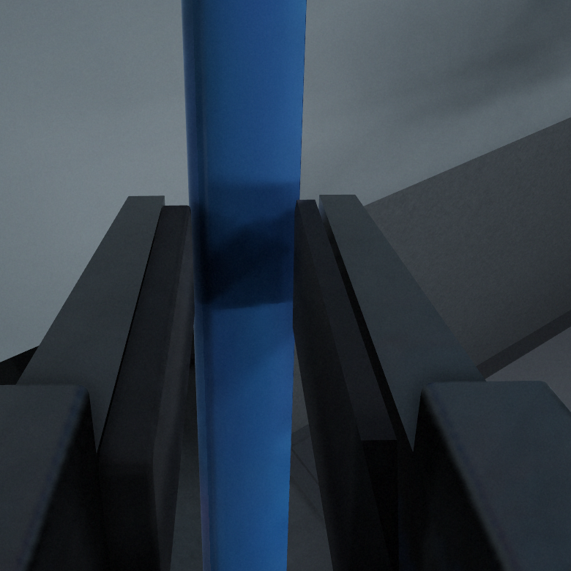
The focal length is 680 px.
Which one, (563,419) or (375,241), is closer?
(563,419)

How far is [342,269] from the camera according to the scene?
61 millimetres

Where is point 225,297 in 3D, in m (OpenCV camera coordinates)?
(-0.007, 0.001, 0.082)

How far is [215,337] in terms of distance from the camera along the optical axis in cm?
8.4

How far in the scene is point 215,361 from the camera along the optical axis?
0.086 m

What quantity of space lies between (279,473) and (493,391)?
0.217 feet

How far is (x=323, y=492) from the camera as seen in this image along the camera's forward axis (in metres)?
0.055

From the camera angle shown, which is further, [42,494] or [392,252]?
[392,252]

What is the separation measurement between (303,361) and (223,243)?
0.059 feet

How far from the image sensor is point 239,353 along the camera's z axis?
3.38 inches

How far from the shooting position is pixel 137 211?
0.232ft

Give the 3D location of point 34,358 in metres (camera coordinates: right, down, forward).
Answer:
(-0.017, 0.005, 0.045)

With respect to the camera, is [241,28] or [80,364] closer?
[80,364]

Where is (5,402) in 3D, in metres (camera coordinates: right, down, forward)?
(-0.014, 0.006, 0.033)

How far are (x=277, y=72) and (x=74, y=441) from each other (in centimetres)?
5.1

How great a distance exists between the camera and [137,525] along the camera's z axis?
0.040m

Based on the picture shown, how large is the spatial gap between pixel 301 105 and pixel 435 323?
1.33 inches

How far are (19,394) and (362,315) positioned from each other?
0.088 ft

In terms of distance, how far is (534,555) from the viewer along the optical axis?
26mm

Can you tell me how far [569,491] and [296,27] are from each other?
0.055 meters

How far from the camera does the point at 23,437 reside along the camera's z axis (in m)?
0.031
